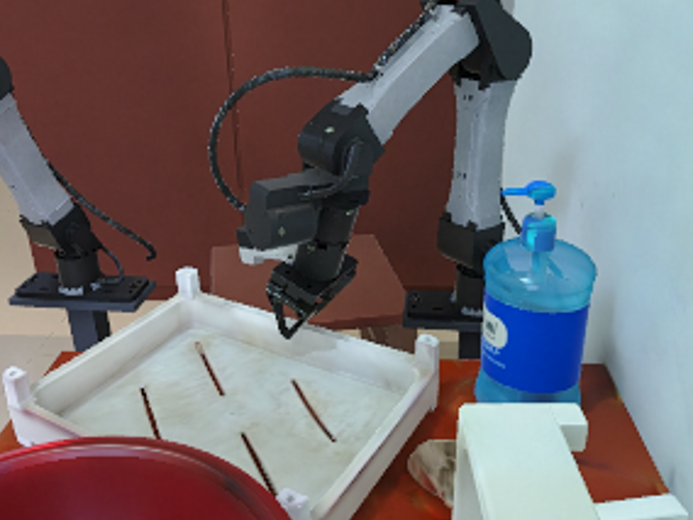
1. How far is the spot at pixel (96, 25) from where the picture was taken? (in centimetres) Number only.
169.5
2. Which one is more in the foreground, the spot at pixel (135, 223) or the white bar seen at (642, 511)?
white bar seen at (642, 511)
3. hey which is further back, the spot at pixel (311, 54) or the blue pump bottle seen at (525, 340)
spot at pixel (311, 54)
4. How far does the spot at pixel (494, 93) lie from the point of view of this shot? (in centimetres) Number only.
82.4
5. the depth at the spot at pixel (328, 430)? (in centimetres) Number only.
76.4
